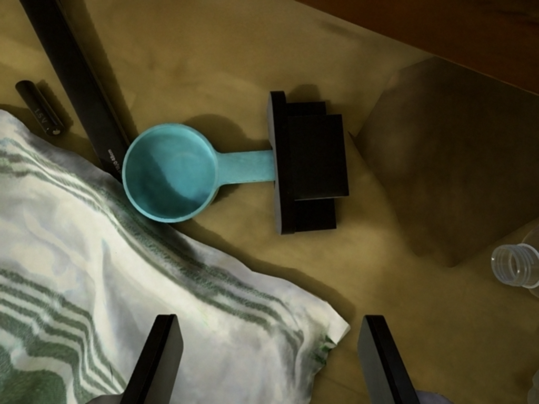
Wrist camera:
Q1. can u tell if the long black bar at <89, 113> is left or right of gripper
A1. left

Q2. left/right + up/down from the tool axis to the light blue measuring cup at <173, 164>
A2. left by 3.1 inches; up by 0.5 inches

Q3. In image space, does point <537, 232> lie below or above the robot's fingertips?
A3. above

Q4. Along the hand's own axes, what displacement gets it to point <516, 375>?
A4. right by 7.3 inches; down by 4.7 inches; forward by 1.7 inches

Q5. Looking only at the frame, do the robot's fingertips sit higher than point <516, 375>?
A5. yes

